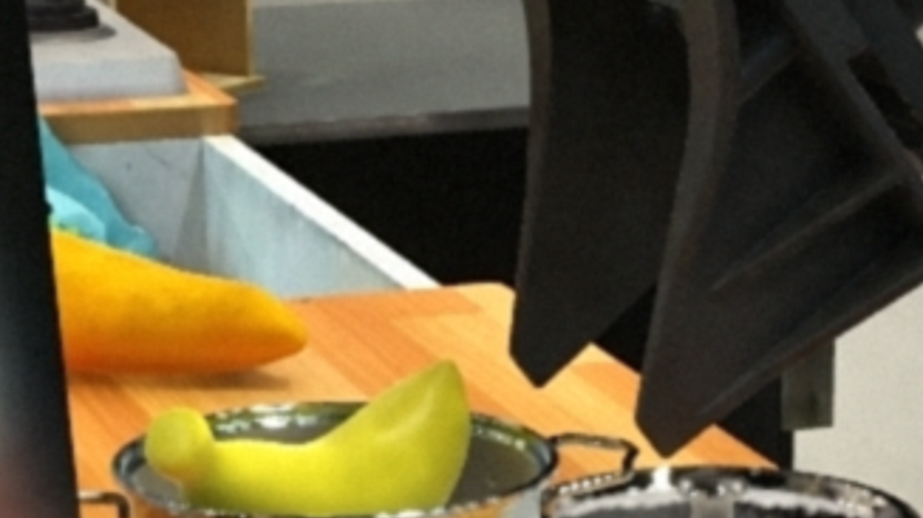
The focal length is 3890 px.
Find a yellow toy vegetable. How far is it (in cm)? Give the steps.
Pixel: (239, 321)
Opposite edges: (154, 376), (183, 272)
Size in the image = √((183 - 154)² + (376 - 272)²) = 108 px
True size ≈ 2.9 cm
Depth = focal length · true size / size in the image = 3890 · 2.9 / 108 = 104.5 cm
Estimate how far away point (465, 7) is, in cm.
260.7
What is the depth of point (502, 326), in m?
1.118
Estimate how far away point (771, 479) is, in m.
0.951
